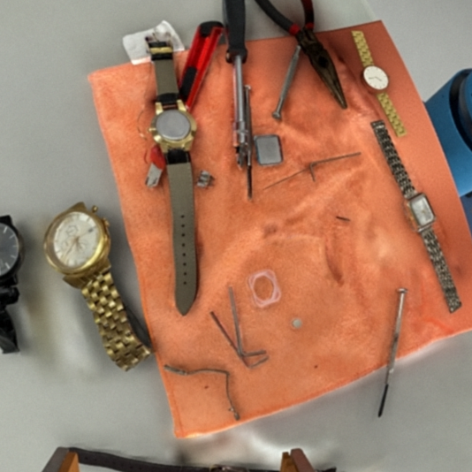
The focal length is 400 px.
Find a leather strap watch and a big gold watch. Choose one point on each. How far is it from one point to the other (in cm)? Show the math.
Leather strap watch: pixel (170, 124), depth: about 27.6 cm
Big gold watch: pixel (73, 248), depth: about 25.4 cm
Gap across the image: about 10.6 cm
Depth gap = 27.6 - 25.4 = 2.2 cm
Distance = sqrt(gap across the image^2 + depth gap^2) = sqrt(10.6^2 + 2.2^2) = 10.8 cm
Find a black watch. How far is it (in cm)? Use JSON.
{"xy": [4, 239], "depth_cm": 26.0}
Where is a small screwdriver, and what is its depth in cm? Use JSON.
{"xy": [394, 343], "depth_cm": 24.8}
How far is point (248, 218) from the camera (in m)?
0.280
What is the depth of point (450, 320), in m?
0.257
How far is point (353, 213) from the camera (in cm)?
28.1
